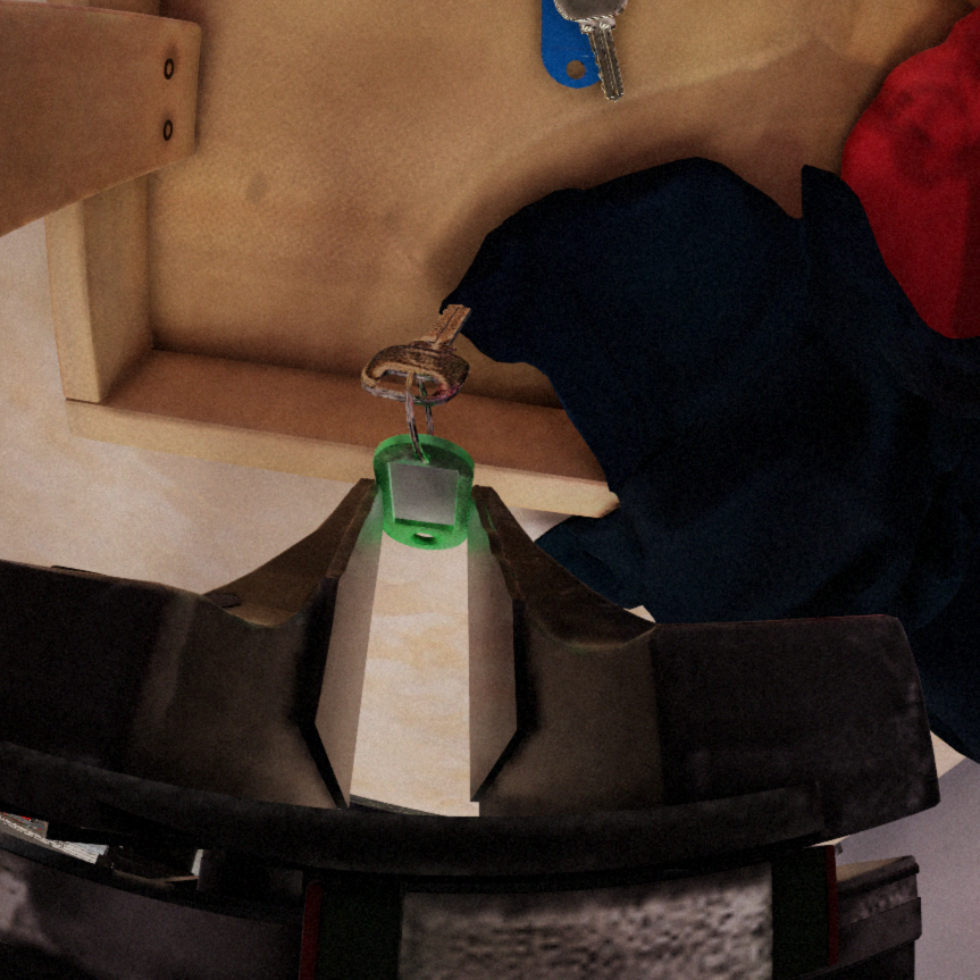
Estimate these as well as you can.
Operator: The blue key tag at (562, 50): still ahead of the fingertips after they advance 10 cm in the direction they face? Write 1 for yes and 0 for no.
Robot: 1
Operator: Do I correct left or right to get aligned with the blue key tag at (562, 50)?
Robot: Right.
